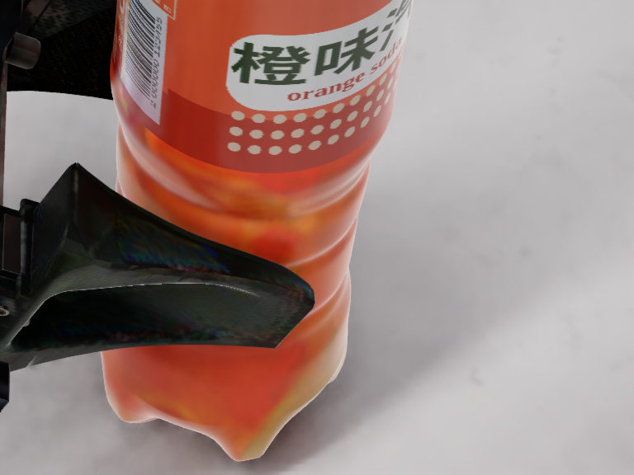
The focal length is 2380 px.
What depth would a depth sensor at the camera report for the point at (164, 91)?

Around 48.7 cm

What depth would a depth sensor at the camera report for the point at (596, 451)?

Around 60.9 cm

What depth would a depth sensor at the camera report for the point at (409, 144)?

Around 67.2 cm

